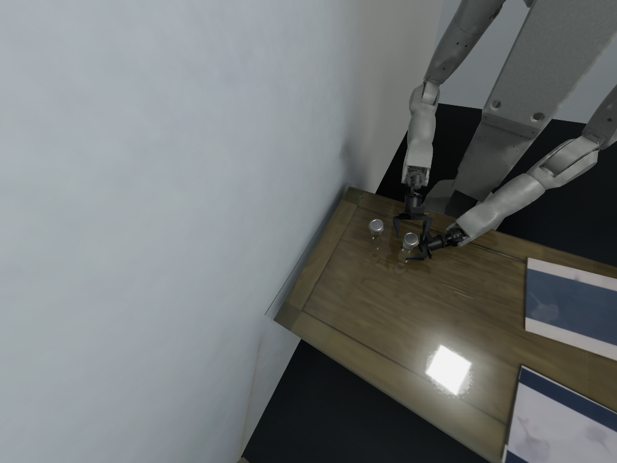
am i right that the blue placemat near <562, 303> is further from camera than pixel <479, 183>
No
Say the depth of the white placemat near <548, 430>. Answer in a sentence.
I'd say 23.0 in.
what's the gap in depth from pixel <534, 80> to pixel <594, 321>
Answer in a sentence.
It's 5.1 in deeper.
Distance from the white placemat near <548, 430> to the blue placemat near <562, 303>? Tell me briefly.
16.8 in or so.
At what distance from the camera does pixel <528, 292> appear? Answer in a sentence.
It's about 29.3 in away.
